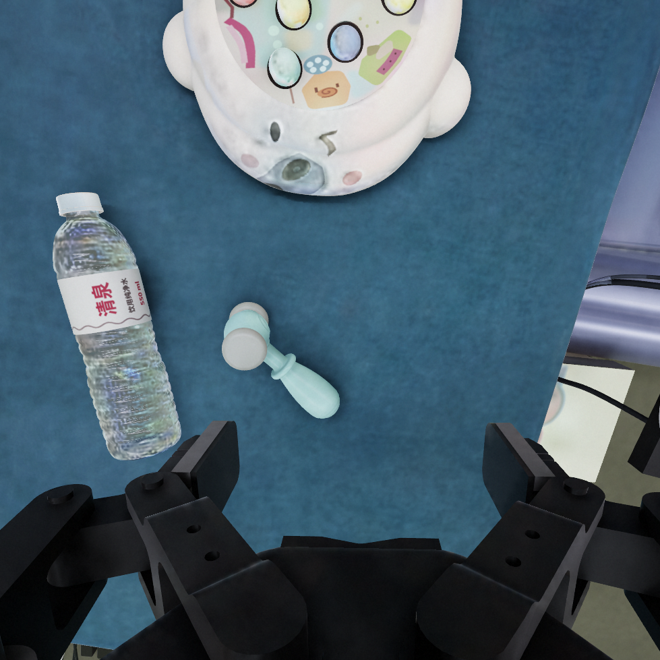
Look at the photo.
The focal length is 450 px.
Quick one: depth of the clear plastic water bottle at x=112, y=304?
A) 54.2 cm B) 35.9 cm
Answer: B
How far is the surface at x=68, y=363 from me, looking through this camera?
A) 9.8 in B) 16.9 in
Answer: B
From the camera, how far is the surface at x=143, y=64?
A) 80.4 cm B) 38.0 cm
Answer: B
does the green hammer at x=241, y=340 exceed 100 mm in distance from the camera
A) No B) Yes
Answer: B
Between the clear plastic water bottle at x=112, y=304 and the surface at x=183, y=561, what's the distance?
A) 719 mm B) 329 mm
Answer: B
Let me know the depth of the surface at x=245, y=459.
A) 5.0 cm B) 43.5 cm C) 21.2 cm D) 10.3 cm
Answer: B
